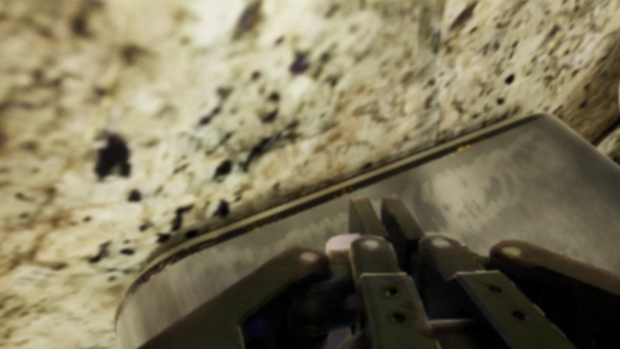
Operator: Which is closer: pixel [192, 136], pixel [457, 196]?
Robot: Pixel [192, 136] is closer.
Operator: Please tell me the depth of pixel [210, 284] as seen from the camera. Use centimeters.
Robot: Approximately 16.1 cm.
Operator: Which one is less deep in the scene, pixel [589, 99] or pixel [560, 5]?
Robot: Pixel [560, 5].
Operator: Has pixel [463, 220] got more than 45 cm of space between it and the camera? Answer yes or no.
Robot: no
